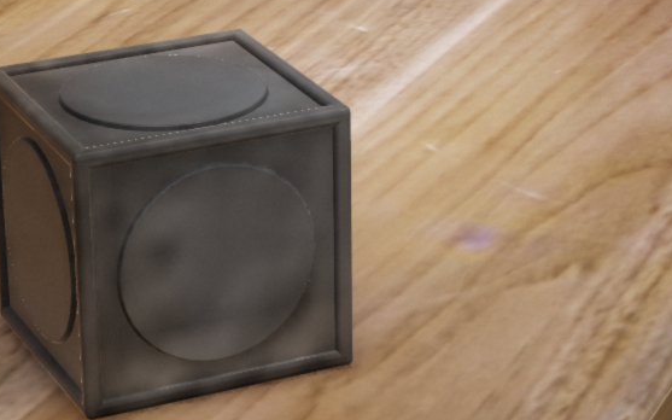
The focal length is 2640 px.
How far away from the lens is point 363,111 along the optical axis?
65.2cm

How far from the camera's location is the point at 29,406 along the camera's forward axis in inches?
19.91

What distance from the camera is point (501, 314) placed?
1.777 feet

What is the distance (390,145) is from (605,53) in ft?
0.28

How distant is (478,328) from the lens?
1.757ft

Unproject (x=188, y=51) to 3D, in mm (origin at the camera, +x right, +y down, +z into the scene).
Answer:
(-30, -32, 534)

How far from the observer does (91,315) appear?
1.610 ft

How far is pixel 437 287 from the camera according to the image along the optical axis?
55.4 cm

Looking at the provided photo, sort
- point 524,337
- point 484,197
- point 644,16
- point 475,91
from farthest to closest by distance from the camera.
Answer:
point 644,16 → point 475,91 → point 484,197 → point 524,337

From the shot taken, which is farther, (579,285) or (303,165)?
(579,285)

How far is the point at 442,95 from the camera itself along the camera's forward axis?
661 mm

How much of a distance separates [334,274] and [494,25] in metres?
0.21

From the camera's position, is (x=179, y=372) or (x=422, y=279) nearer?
(x=179, y=372)

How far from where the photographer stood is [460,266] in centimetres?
56.4

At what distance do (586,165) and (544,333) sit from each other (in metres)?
0.09

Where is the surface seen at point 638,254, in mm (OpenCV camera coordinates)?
(65, 9, 569)

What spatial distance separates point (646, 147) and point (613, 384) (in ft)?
0.42
